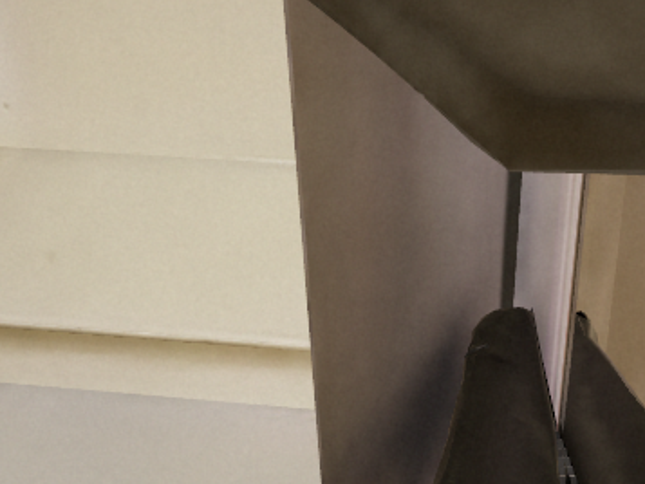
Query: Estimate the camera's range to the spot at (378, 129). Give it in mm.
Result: 77
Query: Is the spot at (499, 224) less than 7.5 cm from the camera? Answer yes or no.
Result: No
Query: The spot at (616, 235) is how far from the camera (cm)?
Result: 17.5
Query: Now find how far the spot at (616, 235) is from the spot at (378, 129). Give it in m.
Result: 0.104
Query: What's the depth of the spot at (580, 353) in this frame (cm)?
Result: 9.8
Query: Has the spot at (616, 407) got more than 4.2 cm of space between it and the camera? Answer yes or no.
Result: Yes
